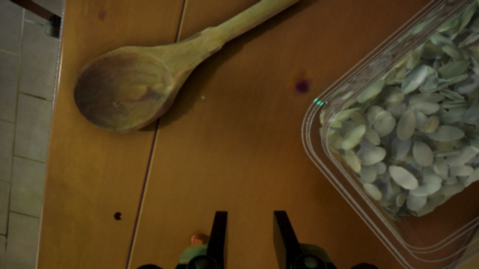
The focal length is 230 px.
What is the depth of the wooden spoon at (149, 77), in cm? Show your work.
True span: about 15.8 cm
Opposite edges: (80, 112), (274, 15)
Span in the image = sqrt((274 - 80)^2 + (112 - 15)^2) = 217 px
Depth = focal length * true span / span in the image = 230 * 15.8 / 217 = 16.7 cm
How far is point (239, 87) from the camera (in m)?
0.18
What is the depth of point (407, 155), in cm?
15.1
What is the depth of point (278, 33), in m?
0.17
